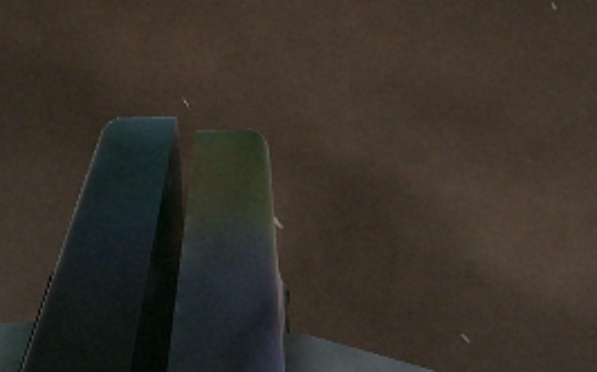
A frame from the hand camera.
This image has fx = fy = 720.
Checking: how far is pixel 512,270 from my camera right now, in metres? 0.123 metres
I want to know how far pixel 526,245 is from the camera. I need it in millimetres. 124 millimetres
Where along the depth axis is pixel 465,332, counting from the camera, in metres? 0.122 metres
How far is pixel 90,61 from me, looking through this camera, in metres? 0.119 metres
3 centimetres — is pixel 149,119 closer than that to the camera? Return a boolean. false
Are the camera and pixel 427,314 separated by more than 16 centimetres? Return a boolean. false
